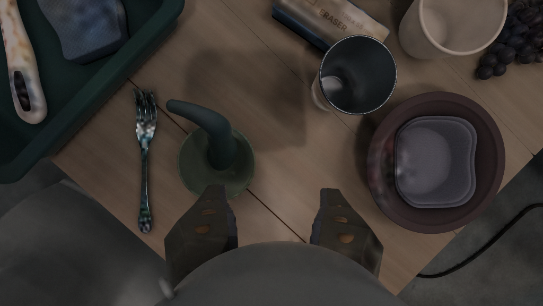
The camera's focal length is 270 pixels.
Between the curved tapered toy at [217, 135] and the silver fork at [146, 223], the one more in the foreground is the curved tapered toy.
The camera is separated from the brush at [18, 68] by 31cm.
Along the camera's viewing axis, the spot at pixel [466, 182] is 33cm out.
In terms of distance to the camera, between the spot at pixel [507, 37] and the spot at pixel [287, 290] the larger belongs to the spot at pixel [507, 37].
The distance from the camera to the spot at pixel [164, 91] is 34cm.
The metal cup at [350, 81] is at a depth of 33cm.
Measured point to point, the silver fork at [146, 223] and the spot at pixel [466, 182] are 40cm apart.
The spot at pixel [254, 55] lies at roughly 34cm from the camera.
